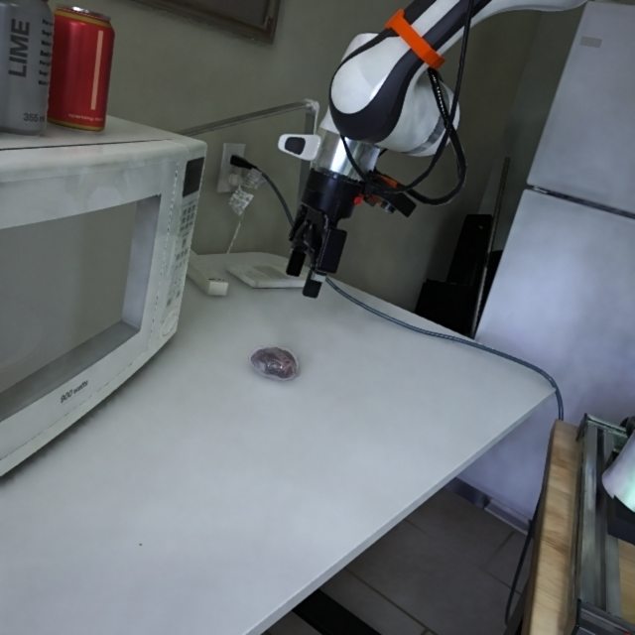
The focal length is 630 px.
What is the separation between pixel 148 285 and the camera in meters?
0.78

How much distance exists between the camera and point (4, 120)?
0.56m

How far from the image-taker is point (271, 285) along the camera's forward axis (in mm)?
1319

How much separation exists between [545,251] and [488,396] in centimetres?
86.7

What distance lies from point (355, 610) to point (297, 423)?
940 mm

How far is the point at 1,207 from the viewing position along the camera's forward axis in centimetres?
47.0

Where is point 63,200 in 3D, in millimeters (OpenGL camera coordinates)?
(-219, 101, -539)

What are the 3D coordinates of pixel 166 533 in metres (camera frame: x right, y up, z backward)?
(-0.140, -0.200, -0.578)

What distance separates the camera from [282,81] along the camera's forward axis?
1.46 meters

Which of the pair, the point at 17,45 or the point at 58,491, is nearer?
the point at 17,45

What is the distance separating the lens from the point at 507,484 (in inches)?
76.99

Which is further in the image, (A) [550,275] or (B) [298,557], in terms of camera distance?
(A) [550,275]

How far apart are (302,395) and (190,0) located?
78.1 centimetres

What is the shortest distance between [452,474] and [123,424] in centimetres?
41.7

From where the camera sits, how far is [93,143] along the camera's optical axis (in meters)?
0.63

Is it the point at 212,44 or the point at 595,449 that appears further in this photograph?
the point at 212,44

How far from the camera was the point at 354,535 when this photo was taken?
63.7cm
